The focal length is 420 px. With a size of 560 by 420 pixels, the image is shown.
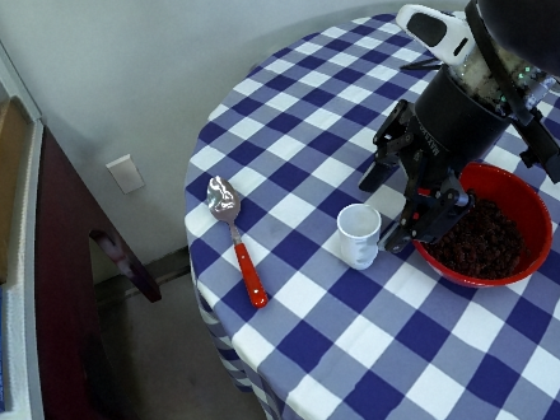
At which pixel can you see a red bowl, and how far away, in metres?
[527, 199], 0.410 metres

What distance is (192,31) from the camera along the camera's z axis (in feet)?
2.844

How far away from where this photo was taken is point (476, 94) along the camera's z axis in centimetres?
28.3

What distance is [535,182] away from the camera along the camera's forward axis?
48.0cm

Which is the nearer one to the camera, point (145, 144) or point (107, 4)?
point (107, 4)

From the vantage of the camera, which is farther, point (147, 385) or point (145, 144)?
point (147, 385)

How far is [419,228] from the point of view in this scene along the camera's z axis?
1.089ft

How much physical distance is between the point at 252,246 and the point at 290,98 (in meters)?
0.295

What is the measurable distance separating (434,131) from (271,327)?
251mm

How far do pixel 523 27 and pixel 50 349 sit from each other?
24.55 inches

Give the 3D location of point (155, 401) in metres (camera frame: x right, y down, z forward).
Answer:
(-0.372, 0.566, 1.114)

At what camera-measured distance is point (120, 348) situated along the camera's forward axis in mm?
1248

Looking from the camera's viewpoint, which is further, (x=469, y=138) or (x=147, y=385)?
(x=147, y=385)

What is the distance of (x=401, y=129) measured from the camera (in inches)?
16.01

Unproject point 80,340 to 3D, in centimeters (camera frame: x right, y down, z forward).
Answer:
(-33.2, 21.4, 61.7)

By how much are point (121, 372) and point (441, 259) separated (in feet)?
3.683

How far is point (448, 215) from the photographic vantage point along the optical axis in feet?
1.034

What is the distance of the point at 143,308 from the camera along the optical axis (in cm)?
133.4
